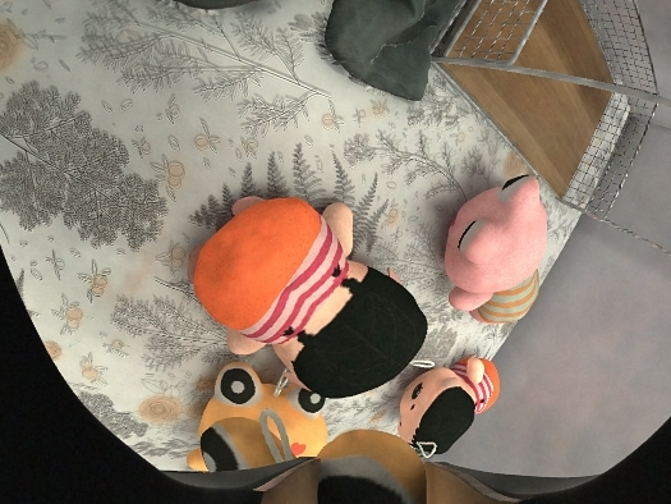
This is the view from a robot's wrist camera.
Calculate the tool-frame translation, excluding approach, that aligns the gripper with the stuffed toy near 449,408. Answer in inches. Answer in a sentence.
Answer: In the gripper frame, pointing the fingers straight at the stuffed toy near 449,408 calls for a shift of 3.6 in to the right and 8.2 in down.
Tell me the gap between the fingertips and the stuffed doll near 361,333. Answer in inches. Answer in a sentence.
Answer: I'd put it at 5.7 in.
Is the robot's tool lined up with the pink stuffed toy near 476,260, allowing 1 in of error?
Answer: no
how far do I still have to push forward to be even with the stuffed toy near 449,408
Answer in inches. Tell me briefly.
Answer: About 10.4 in along the axis.
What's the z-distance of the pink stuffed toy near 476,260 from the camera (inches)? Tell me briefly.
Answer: Depth: 11.7 in.
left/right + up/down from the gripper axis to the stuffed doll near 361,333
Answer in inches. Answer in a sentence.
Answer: Go 0.2 in to the left and 1.4 in down.
